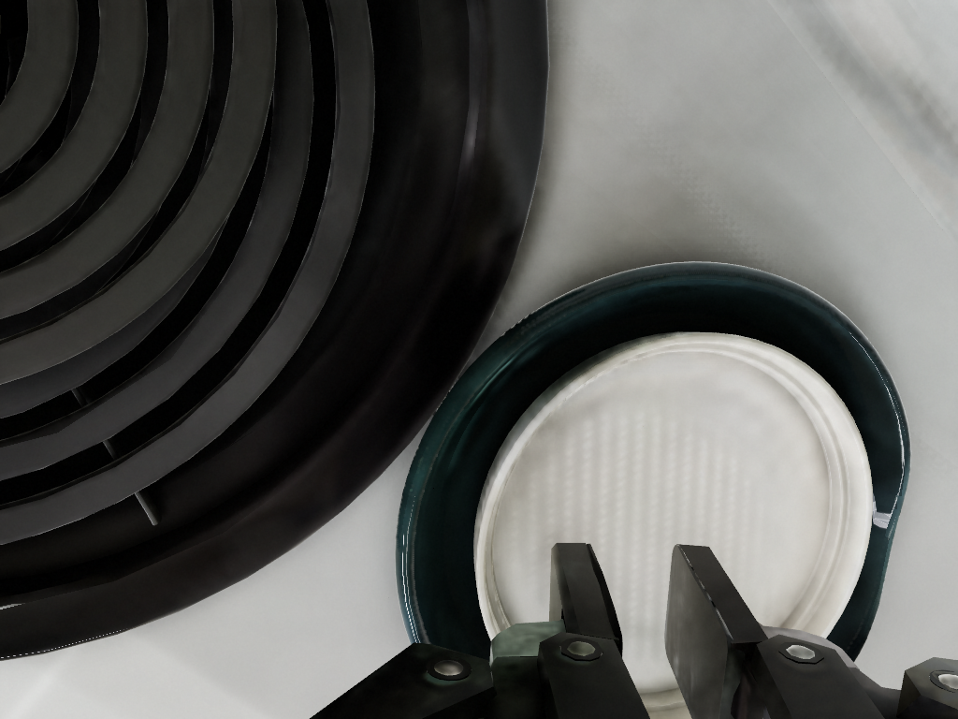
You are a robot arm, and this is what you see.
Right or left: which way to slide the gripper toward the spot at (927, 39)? The answer is right.
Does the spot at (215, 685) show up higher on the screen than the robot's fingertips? No.
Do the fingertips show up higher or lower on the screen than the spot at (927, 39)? The fingertips are lower in the picture.
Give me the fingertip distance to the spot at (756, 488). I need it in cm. I'd put it at 6.1 centimetres.
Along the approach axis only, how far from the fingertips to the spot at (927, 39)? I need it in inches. 2.7 inches from the fingertips.
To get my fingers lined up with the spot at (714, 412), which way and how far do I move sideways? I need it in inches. Close to 1.0 inches right.
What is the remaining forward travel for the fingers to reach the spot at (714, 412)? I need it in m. About 0.044 metres along the axis.
